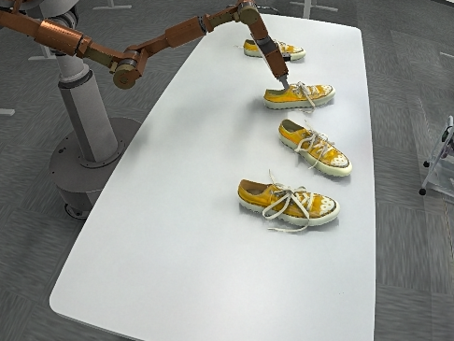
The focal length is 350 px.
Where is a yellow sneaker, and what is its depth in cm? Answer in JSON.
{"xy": [254, 191], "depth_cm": 86.4}
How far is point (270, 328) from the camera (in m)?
0.678
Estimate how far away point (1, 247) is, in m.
1.592
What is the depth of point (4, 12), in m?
0.586
